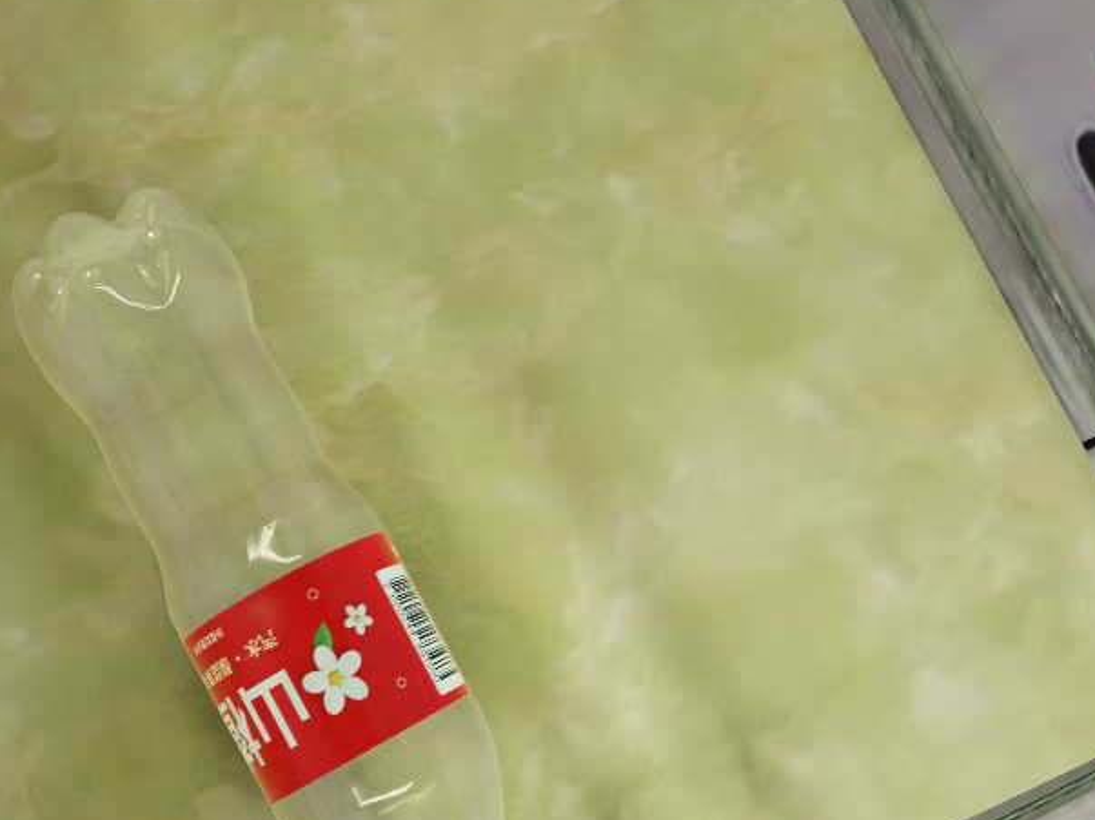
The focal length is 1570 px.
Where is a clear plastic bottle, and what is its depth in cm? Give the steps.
Location: (197, 478)
Endpoints: (190, 658), (395, 549)
Size in the image = sqrt((395 - 190)^2 + (658 - 549)^2) = 232 px
Actual size: about 5.8 cm
Depth = focal length * actual size / size in the image = 1570 * 5.8 / 232 = 39.2 cm
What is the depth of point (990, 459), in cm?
48.5
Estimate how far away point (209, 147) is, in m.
0.476
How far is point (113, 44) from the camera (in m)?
0.481
